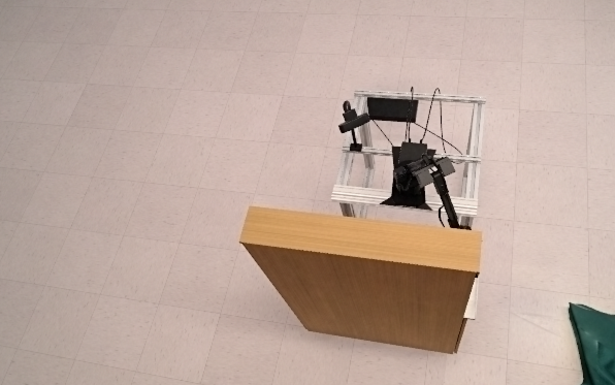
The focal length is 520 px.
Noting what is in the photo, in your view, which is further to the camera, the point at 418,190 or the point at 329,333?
the point at 329,333

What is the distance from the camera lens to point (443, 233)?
1.303 m

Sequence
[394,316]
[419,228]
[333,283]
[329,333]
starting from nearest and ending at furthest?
[419,228]
[333,283]
[394,316]
[329,333]

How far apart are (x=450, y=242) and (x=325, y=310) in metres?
0.694

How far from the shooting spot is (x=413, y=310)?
1.626 meters

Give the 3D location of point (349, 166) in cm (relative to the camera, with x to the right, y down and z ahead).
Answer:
(15.2, -9.4, 190.8)

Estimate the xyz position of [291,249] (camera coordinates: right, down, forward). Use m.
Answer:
(-0.042, 0.148, 1.366)

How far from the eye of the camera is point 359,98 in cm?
206.5

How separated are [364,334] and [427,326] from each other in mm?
368

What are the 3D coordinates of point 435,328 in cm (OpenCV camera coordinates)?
(44.1, 46.7, 176.5)

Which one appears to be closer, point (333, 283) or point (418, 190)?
point (333, 283)

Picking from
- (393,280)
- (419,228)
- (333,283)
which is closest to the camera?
(419,228)

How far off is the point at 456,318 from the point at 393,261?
461 mm

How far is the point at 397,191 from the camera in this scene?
1.784 meters

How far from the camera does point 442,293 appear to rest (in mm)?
1430

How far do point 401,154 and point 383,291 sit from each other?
52.2 centimetres

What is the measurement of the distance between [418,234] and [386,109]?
143.2 cm

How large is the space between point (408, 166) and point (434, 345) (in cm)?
76.9

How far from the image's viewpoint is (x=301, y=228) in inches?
54.52

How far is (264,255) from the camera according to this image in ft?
4.770

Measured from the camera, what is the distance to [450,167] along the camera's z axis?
1.435 metres

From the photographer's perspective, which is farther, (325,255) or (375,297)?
(375,297)

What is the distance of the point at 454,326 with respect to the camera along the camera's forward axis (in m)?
1.696
